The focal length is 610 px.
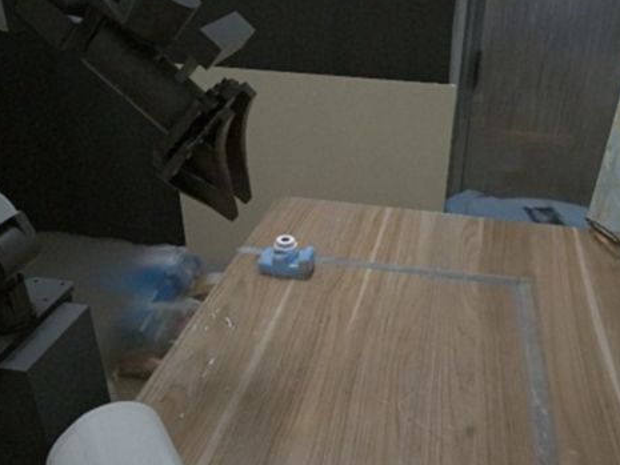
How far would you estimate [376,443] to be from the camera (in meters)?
0.657

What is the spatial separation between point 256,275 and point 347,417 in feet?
1.078

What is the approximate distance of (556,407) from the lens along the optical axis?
69.2cm

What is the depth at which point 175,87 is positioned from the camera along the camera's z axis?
0.604 m

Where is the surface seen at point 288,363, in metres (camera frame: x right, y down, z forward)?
(-0.025, 0.164, 0.777)

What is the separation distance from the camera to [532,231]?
3.522ft

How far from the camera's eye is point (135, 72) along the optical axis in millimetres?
597

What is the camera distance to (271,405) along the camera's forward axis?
0.713m

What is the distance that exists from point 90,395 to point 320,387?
38.3 cm

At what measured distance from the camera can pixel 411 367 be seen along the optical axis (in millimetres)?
763

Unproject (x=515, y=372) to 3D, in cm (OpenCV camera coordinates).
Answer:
(25.8, 17.6, 74.7)

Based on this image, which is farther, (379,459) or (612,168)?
(612,168)

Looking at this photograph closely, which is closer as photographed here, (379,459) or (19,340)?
(379,459)

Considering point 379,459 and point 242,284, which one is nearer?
point 379,459

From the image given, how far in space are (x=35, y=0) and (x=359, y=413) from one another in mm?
522

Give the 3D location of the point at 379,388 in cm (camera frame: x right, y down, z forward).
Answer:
(8.4, 18.8, 73.1)

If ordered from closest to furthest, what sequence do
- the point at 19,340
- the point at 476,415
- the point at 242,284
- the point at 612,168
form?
1. the point at 476,415
2. the point at 19,340
3. the point at 242,284
4. the point at 612,168

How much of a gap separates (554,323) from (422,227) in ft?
1.066

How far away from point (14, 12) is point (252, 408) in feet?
1.521

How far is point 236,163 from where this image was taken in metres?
0.670

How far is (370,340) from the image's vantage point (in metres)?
0.812

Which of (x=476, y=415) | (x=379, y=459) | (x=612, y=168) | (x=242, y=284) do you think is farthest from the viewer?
(x=612, y=168)

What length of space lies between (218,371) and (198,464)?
0.467 feet
